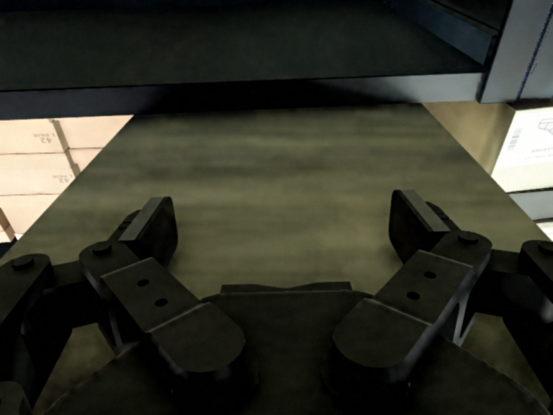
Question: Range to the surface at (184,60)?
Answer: 34.5cm

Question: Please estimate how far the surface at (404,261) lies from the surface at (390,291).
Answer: 6.2cm

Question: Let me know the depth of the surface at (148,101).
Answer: 28.4cm

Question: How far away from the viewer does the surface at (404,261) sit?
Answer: 13.4cm

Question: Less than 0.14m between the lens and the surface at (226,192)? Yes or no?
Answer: no

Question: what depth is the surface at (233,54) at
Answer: 35.8cm

